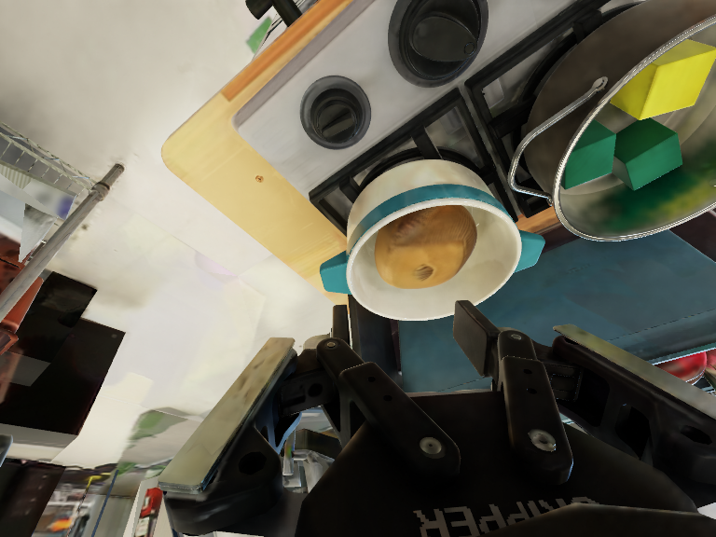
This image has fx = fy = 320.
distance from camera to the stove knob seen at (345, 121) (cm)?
21.0

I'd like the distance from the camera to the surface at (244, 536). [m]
0.066

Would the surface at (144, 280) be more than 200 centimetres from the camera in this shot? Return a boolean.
false

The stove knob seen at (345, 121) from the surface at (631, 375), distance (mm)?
193

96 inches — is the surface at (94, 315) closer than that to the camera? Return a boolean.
true

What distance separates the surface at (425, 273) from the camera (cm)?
24.2

